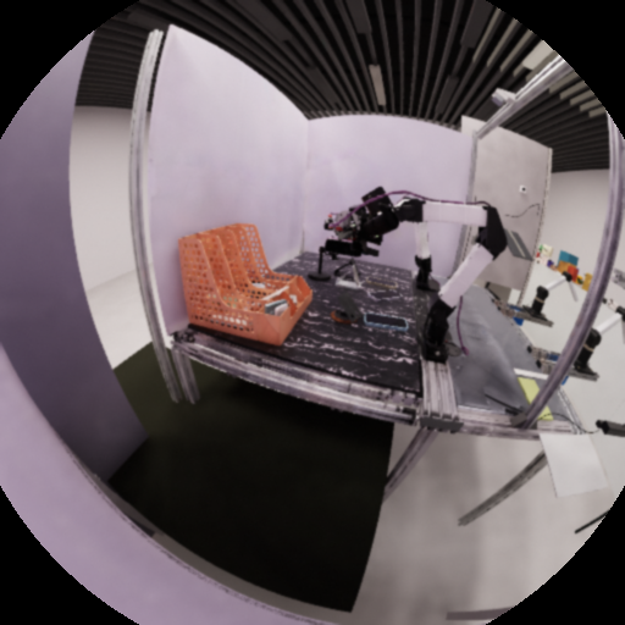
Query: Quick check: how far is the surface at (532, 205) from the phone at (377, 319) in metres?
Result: 1.803
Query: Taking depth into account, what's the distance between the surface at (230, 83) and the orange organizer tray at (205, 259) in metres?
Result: 0.655
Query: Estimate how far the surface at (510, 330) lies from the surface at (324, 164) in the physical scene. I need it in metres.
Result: 1.397
